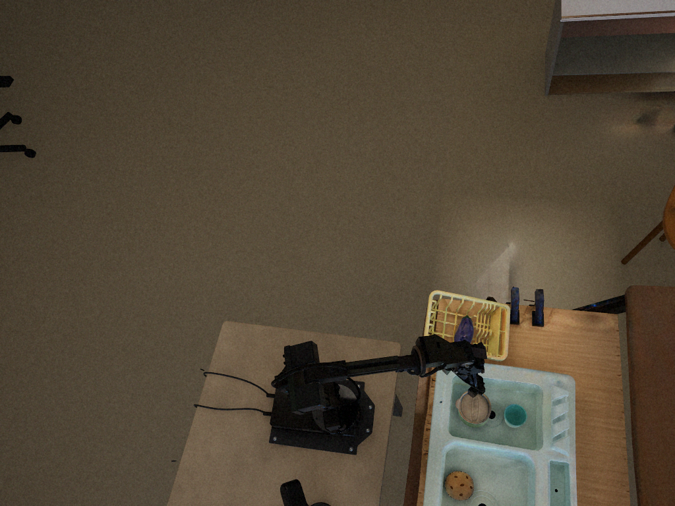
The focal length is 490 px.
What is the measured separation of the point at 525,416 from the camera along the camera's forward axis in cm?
94.5

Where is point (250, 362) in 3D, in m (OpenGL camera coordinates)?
(-0.217, -0.271, -1.218)

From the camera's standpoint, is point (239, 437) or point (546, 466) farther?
point (239, 437)

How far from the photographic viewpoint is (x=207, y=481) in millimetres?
1105

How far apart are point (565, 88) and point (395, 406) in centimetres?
169.4

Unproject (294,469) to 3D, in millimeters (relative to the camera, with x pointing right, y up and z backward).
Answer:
(-93, -476, -1078)

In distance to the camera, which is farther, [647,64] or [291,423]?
[647,64]

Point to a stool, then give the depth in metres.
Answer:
(668,221), 1.451 metres

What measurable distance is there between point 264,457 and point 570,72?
206.6 centimetres

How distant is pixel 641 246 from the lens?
1.73m

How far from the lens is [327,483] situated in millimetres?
1051

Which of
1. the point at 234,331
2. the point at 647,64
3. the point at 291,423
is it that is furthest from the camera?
the point at 647,64

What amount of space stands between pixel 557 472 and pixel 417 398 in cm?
30.3

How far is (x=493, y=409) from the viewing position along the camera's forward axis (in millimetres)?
1007

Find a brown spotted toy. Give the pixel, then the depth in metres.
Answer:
(454, 480), 0.939 metres

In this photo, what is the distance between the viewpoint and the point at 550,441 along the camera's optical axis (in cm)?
91.0

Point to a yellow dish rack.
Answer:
(496, 349)

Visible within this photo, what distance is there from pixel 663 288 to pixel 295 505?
818mm

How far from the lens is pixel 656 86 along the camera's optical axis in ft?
7.18

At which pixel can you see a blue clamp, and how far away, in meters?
(539, 311), 1.080 meters

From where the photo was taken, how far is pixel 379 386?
112.4cm
